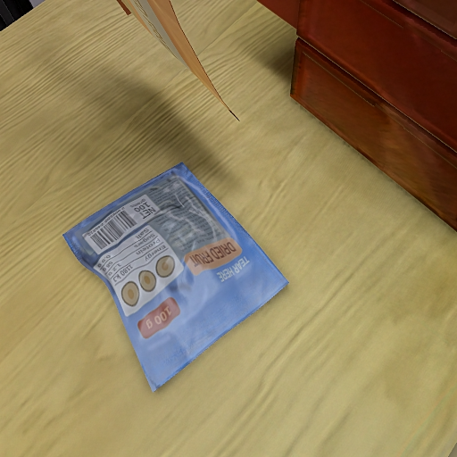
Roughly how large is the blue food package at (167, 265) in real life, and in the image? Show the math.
Actual size: about 12.2 cm
Opposite edges: (117, 306), (231, 215)
Apparent size = sqrt((231 - 117)^2 + (306 - 215)^2) = 146 px
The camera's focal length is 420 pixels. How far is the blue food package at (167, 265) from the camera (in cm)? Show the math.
Distance = focal length * actual size / apparent size = 420 * 12.2 / 146 = 35.1 cm
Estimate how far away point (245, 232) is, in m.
0.36
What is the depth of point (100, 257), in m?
0.36
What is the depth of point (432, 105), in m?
0.29
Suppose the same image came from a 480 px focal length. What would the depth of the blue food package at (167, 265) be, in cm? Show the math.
Distance = focal length * actual size / apparent size = 480 * 12.2 / 146 = 40.1 cm
